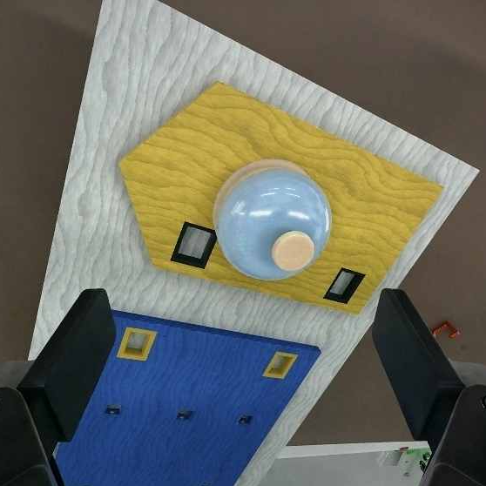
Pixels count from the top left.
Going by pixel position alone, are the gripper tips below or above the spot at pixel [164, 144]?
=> Below
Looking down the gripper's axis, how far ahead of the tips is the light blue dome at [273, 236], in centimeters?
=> 4.2
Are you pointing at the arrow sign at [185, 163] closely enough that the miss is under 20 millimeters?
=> No
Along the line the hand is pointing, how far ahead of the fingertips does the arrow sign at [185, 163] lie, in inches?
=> 2.7
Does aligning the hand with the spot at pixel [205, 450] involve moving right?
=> No
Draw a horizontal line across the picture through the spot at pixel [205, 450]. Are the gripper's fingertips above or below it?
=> Above
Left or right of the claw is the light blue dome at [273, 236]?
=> right
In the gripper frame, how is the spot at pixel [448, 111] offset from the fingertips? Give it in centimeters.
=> right: 17.1, up: 3.1, forward: 20.7
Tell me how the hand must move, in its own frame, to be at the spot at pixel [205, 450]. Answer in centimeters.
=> left: 3.5, down: 22.2, forward: 6.7
